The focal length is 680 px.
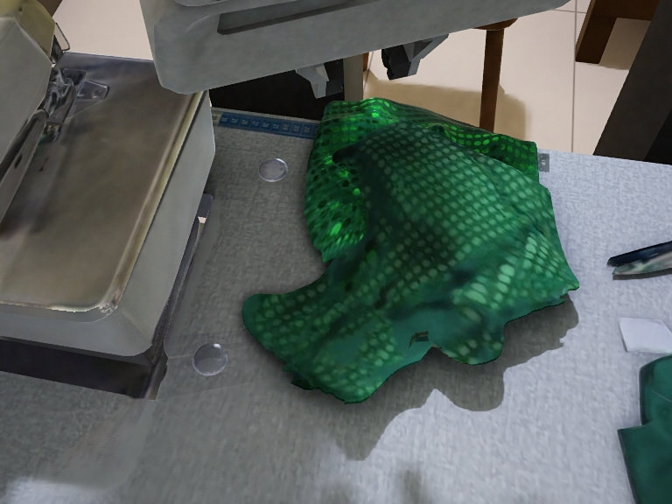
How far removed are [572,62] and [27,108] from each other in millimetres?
1560

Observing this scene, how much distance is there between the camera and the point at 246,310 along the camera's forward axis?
1.721 feet

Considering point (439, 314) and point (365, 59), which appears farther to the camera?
point (365, 59)

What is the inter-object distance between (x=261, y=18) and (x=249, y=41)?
12 millimetres

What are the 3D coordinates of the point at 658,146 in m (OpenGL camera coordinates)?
(0.312, 0.102, -0.663)

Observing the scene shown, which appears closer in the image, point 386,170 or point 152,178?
point 152,178

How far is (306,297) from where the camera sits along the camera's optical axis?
1.741ft

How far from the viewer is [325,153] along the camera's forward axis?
23.34 inches

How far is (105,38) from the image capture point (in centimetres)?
183.2

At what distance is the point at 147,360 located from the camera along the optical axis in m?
0.541

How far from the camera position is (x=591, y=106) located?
1.643 metres

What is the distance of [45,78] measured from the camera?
44.8cm

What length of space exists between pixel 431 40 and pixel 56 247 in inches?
10.65

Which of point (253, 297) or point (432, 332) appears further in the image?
point (253, 297)

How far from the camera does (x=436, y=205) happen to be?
1.760 feet

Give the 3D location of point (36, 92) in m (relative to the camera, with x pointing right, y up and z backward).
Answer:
(-0.193, 0.103, -0.440)

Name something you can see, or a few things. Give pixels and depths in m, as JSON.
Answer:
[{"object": "small white scrap", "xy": [660, 342], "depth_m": 0.502}, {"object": "black handled scissors", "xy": [661, 252], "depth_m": 0.541}, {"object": "green patterned fabric", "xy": [395, 303], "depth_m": 0.511}]

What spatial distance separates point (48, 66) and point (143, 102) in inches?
2.92
